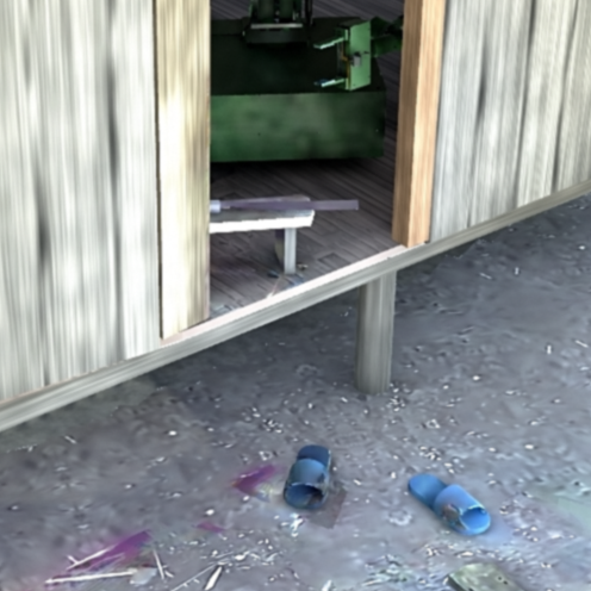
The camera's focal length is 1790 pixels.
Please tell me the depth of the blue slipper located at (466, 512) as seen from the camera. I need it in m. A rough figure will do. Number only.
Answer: 4.3
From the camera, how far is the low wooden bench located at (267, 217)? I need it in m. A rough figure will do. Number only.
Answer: 4.2
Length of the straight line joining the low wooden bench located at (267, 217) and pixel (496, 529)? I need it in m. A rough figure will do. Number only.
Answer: 0.9
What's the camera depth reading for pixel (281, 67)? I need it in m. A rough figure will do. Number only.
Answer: 4.8
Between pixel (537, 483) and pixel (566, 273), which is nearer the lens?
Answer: pixel (537, 483)
